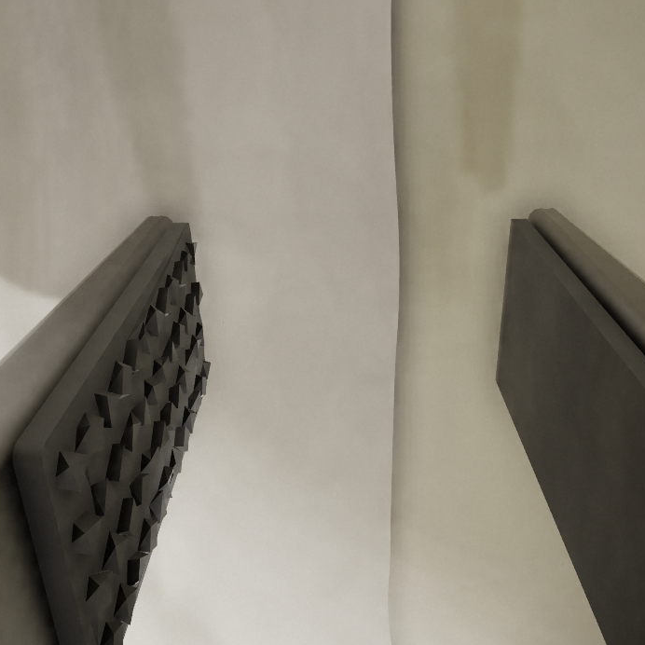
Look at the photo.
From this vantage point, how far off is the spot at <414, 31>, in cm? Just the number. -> 10
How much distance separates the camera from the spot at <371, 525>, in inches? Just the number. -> 5
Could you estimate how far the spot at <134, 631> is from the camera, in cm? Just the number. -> 15
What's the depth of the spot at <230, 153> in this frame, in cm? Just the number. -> 10
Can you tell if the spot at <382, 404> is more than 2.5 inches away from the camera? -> yes
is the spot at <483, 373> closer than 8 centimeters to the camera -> no
